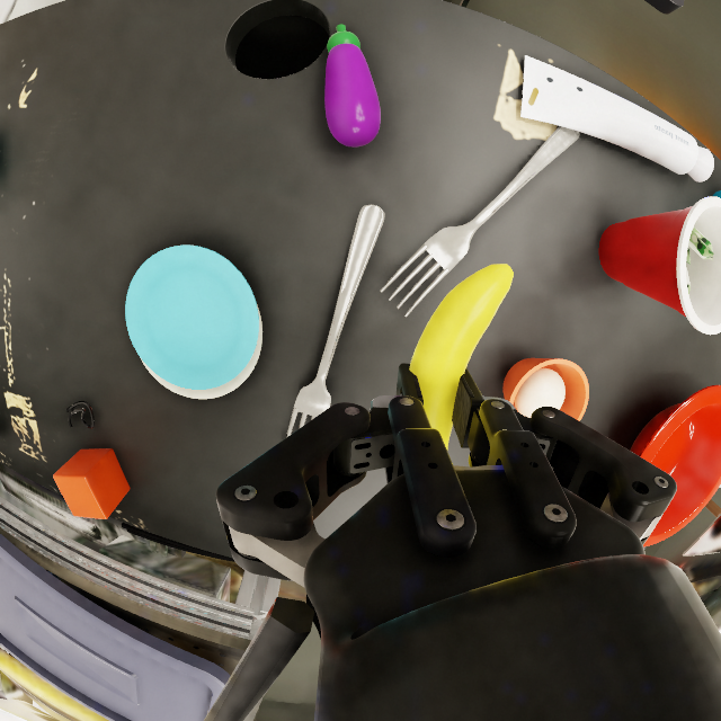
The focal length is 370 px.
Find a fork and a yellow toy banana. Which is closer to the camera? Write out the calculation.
Fork: at (372, 222), depth ≈ 22.1 cm
Yellow toy banana: at (444, 359), depth ≈ 14.5 cm
Depths: 14.5 < 22.1
Closer to the camera: yellow toy banana
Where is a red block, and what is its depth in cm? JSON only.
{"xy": [91, 488], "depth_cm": 23.1}
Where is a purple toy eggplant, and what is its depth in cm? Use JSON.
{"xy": [352, 71], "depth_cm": 16.8}
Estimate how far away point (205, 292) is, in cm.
22.5
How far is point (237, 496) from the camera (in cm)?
8.0
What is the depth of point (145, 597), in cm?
25.7
